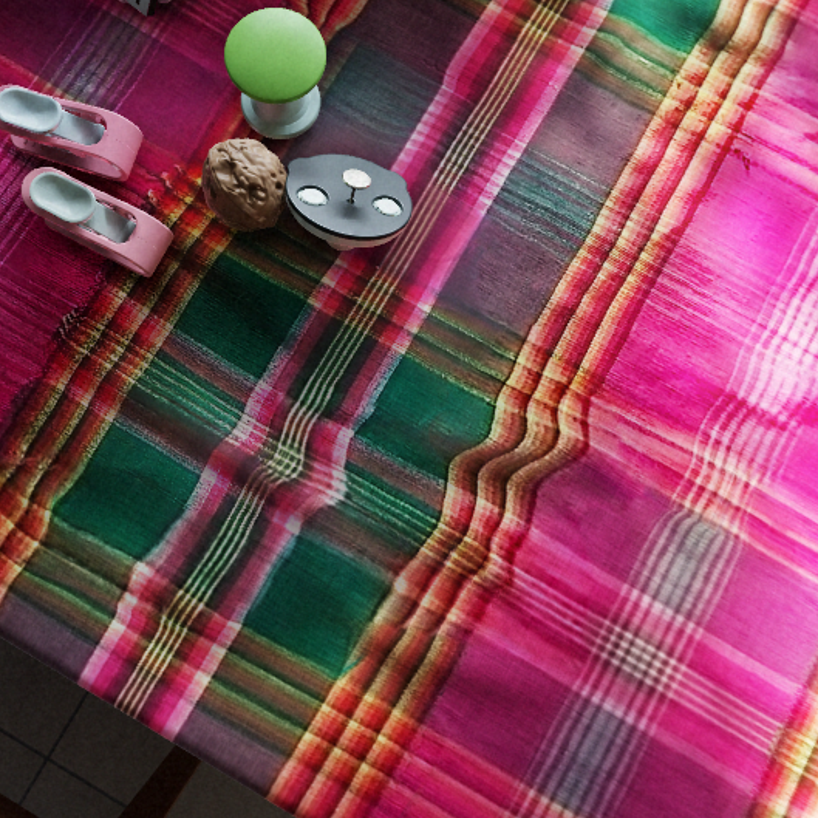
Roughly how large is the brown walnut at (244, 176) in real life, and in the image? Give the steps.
Physical size ~ 3.1 cm
Endpoints: (244, 139), (244, 231)
Size in the image = 231 - 139 = 92 px
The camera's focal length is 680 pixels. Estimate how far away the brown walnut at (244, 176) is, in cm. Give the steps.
Depth = focal length * physical size / size in the image = 680 * 3.1 / 92 = 22.9 cm
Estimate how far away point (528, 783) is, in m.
0.237
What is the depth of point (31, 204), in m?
0.240
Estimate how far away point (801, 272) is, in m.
0.264
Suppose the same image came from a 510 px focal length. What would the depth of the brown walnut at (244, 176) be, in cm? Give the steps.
Depth = focal length * physical size / size in the image = 510 * 3.1 / 92 = 17.2 cm
